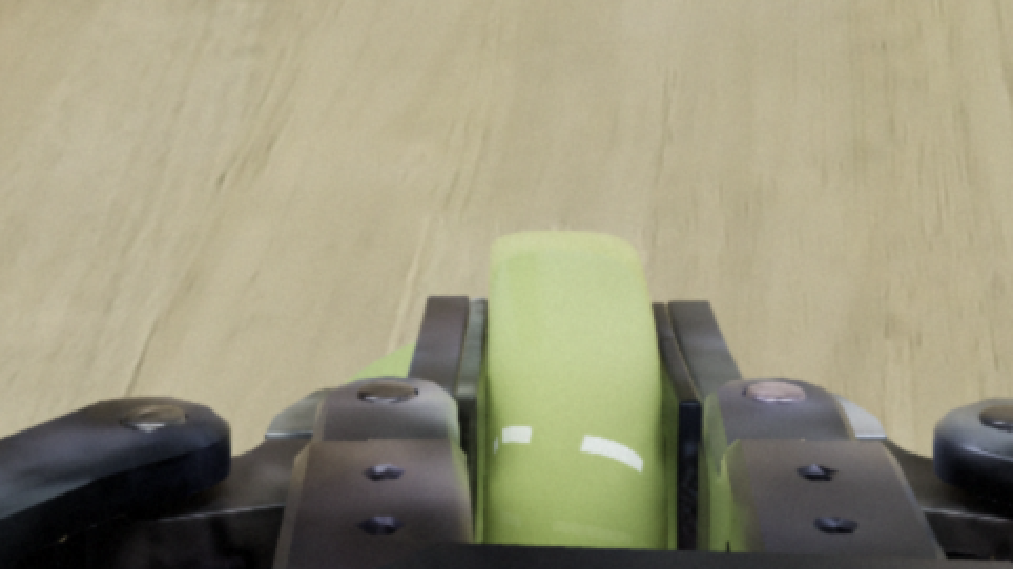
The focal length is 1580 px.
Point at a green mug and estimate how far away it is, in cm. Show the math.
Location: (591, 320)
Endpoints: (485, 387), (661, 391)
Size in the image = sqrt((661 - 485)^2 + (391 - 387)^2) = 176 px
True size: about 1.7 cm
Distance from the camera = focal length * true size / size in the image = 1580 * 1.7 / 176 = 15.3 cm
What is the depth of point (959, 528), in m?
0.124
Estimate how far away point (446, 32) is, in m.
0.402
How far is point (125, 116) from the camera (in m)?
0.385
